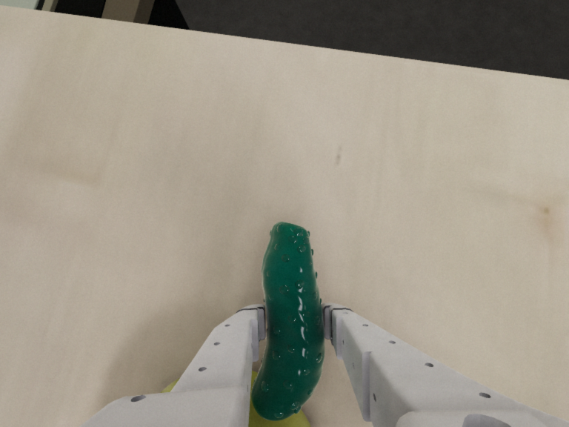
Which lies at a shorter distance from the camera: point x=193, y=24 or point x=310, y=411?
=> point x=310, y=411
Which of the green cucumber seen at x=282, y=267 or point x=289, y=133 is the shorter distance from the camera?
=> green cucumber seen at x=282, y=267
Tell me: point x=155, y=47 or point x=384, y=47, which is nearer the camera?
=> point x=155, y=47
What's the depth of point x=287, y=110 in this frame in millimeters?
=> 139
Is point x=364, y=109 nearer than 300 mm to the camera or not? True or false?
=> True
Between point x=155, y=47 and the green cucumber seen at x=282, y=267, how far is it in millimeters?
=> 172
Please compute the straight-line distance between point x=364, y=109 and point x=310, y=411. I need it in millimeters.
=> 169
